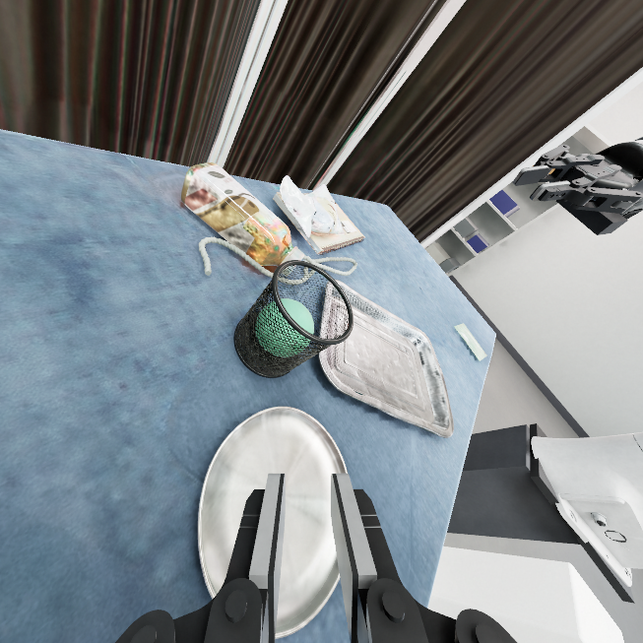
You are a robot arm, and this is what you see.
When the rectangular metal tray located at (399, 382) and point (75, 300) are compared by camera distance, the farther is the rectangular metal tray located at (399, 382).
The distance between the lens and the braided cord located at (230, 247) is 30.5 cm.
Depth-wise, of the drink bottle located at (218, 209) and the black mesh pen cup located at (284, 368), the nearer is the black mesh pen cup.
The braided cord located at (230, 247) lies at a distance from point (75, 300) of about 16.9 cm.
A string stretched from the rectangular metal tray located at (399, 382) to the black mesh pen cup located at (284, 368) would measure 22.5 cm.
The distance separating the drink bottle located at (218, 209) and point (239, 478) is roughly 28.4 cm.
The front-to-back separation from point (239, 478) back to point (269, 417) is 3.5 cm.
